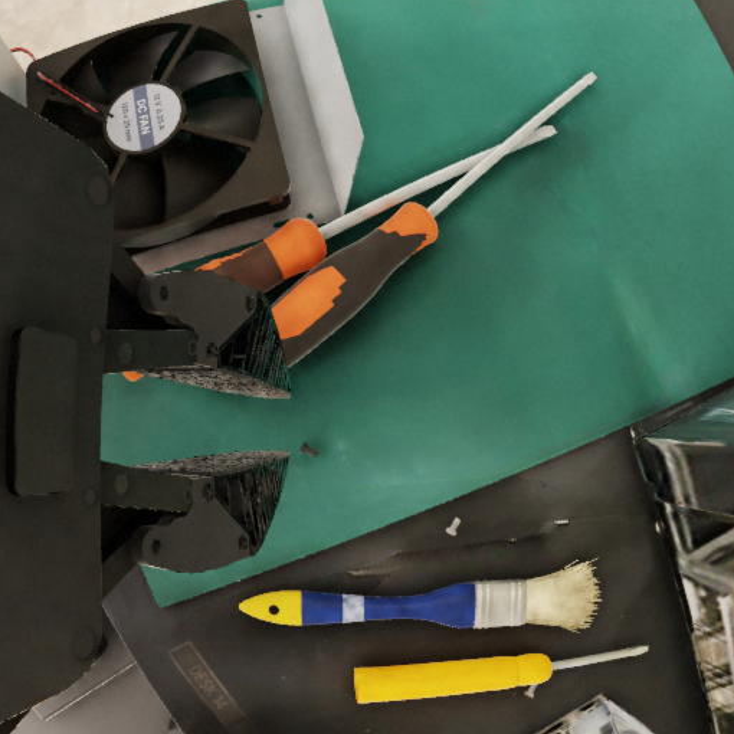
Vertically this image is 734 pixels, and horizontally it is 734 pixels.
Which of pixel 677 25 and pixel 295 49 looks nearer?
pixel 295 49

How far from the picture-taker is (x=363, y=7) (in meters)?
0.291

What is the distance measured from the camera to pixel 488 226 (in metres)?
0.286

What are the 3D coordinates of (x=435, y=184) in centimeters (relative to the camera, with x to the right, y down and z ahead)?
(3.2, -9.1, 27.6)

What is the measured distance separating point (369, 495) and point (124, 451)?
119mm

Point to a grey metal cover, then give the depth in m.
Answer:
[298, 105], 0.278 m

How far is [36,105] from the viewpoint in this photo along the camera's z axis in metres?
0.238

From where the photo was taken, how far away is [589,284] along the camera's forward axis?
0.953 feet

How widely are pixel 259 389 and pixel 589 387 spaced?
18.4cm

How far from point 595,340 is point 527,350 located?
0.040 metres

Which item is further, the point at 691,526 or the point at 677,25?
the point at 677,25

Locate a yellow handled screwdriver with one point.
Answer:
[413, 682]

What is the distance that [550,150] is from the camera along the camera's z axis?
11.64 inches

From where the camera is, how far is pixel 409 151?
0.936 ft

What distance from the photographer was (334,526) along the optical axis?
0.263 m

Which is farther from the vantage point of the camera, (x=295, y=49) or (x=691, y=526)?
(x=295, y=49)

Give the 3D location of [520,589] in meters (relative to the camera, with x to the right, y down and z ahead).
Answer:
(0.075, 0.111, 0.263)

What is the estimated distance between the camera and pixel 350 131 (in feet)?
0.681

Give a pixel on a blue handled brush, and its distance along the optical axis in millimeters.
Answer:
(567,595), 266 millimeters

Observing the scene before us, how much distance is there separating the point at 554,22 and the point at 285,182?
0.212 metres
